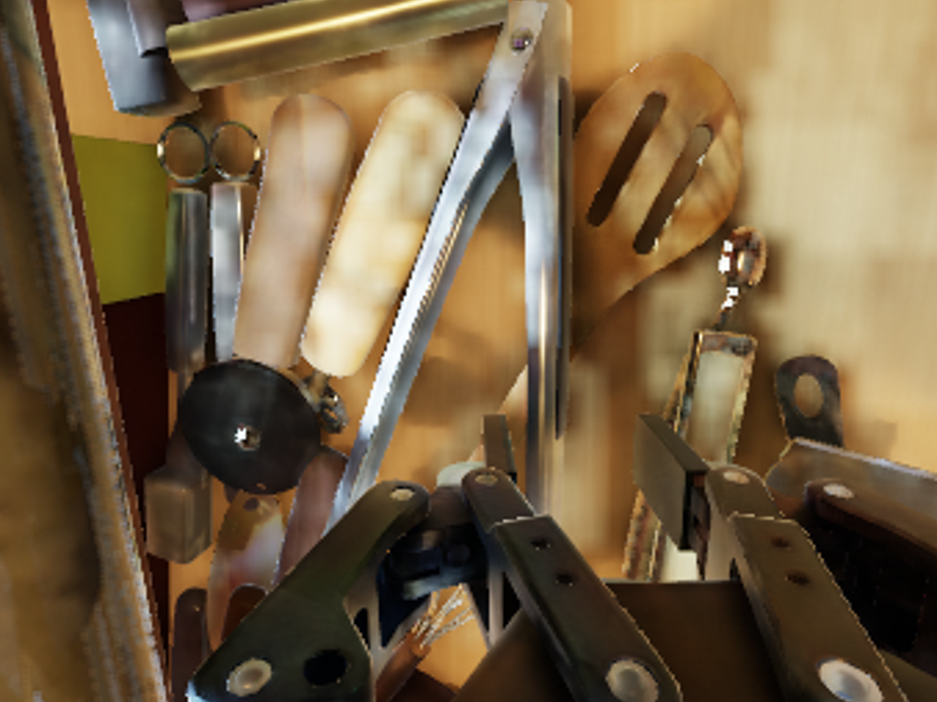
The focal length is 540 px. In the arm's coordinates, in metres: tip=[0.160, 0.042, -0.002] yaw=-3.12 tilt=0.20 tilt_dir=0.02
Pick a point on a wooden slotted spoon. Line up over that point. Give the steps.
Wooden slotted spoon: pixel (592, 266)
Spot straight below the gripper: (568, 395)
Gap right in the picture ~ 0.007 m
Gap up in the picture ~ 0.051 m
Picture right, in the arm's axes = (cos(yaw), sin(yaw)) = (cos(-3.12), sin(-3.12)) = (-1.000, -0.022)
Picture up, in the arm's axes = (-sin(yaw), cos(yaw)) = (0.022, -1.000)
Move = gap right * picture right + gap up * picture up = 0.007 * (-1.000, -0.022) + 0.051 * (0.022, -1.000) = (-0.006, -0.051) m
Target = tip + move = (0.160, 0.042) + (-0.006, -0.051) = (0.154, -0.009) m
Length of the move = sqrt((-0.006)**2 + (-0.051)**2) = 0.051 m
Lined up to begin with (within 0.02 m)? 0.051 >= 0.02, so no
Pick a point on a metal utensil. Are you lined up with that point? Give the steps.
Metal utensil: pixel (228, 241)
Spot straight below the gripper: (568, 395)
Gap right in the picture ~ -0.133 m
Gap up in the picture ~ 0.060 m
Picture right, in the arm's axes = (cos(yaw), sin(yaw)) = (cos(-3.12), sin(-3.12)) = (-1.000, -0.022)
Picture up, in the arm's axes = (-sin(yaw), cos(yaw)) = (0.022, -1.000)
Move = gap right * picture right + gap up * picture up = -0.133 * (-1.000, -0.022) + 0.060 * (0.022, -1.000) = (0.134, -0.057) m
Target = tip + move = (0.160, 0.042) + (0.134, -0.057) = (0.294, -0.015) m
Length of the move = sqrt(0.134**2 + (-0.057)**2) = 0.146 m
Lined up (within 0.02 m)? 0.146 >= 0.02, so no
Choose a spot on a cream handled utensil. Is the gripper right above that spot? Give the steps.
Cream handled utensil: pixel (380, 192)
Spot straight below the gripper: (568, 395)
Gap right in the picture ~ -0.066 m
Gap up in the picture ~ 0.076 m
Picture right, in the arm's axes = (cos(yaw), sin(yaw)) = (cos(-3.12), sin(-3.12)) = (-1.000, -0.022)
Picture up, in the arm's axes = (-sin(yaw), cos(yaw)) = (0.022, -1.000)
Move = gap right * picture right + gap up * picture up = -0.066 * (-1.000, -0.022) + 0.076 * (0.022, -1.000) = (0.068, -0.075) m
Target = tip + move = (0.160, 0.042) + (0.068, -0.075) = (0.228, -0.033) m
Length of the move = sqrt(0.068**2 + (-0.075)**2) = 0.101 m
Lined up (within 0.02 m)? 0.101 >= 0.02, so no
